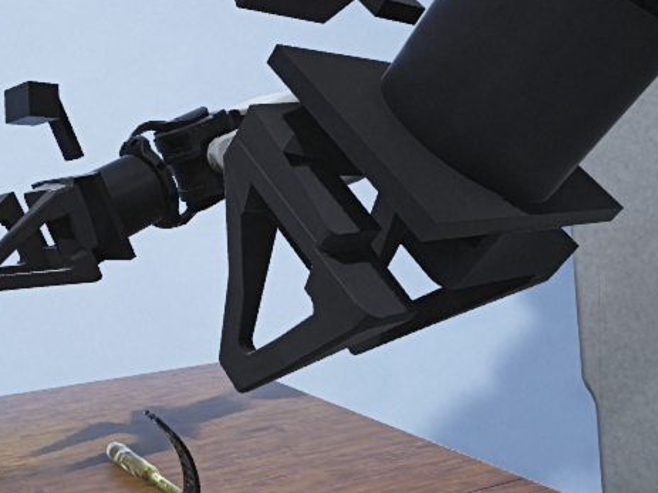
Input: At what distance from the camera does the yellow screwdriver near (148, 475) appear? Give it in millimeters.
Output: 554
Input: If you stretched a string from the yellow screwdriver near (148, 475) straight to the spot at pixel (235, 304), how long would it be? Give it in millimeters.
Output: 359
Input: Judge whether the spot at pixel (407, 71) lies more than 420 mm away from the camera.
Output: no
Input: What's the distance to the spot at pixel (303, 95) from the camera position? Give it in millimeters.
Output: 195
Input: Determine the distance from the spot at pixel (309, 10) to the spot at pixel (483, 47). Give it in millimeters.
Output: 100
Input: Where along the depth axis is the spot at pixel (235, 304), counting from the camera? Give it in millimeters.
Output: 241
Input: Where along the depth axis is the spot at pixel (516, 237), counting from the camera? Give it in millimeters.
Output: 217
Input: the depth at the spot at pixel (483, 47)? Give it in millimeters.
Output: 188
